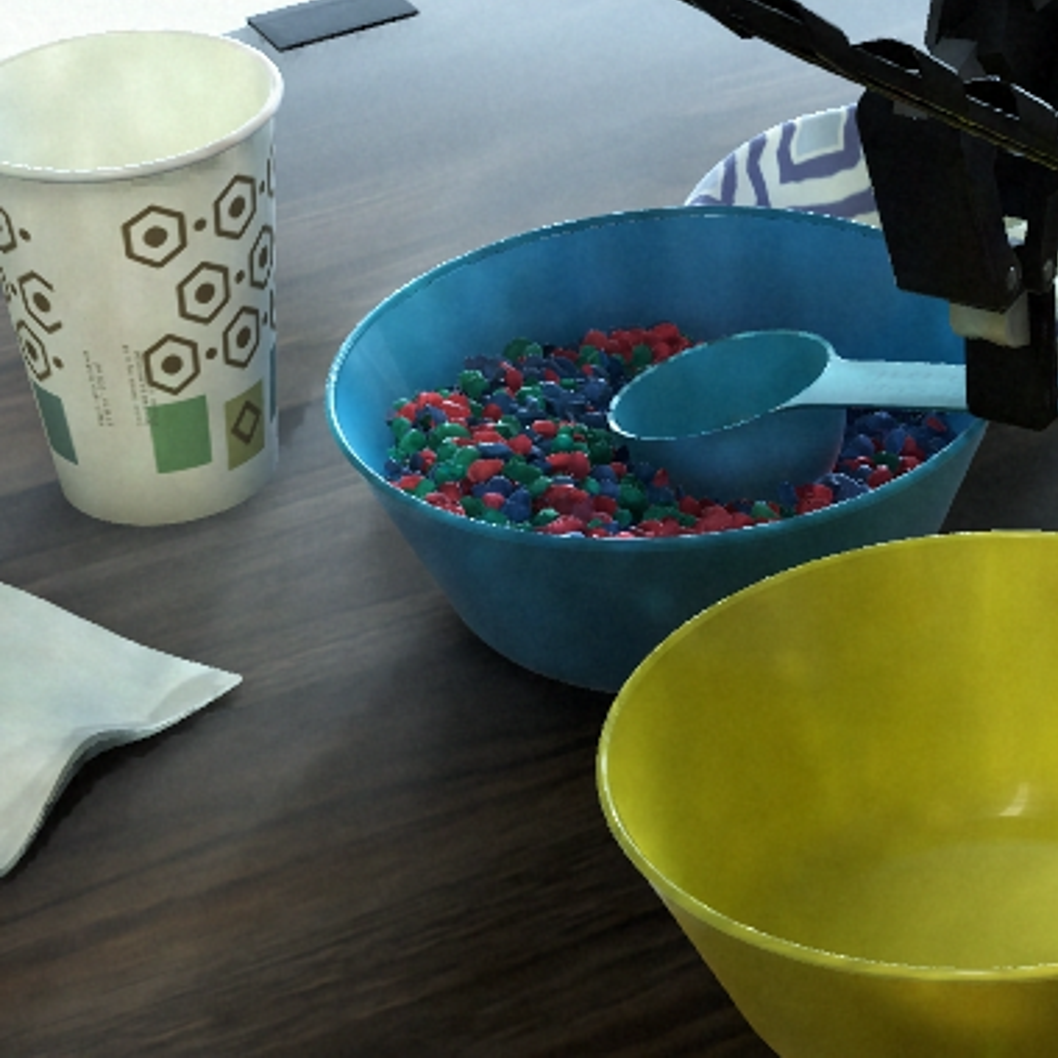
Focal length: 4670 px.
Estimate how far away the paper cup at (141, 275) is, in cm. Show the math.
Real size ≈ 13.6 cm
Edge pixels: (141, 27), (141, 526)
Size in pixels = 526 − 27 = 499 px
Distance = focal length × real size / size in pixels = 4670 × 13.6 / 499 = 127.3 cm
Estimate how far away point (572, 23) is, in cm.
153.3
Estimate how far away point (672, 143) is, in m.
1.452
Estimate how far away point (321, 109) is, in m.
1.486
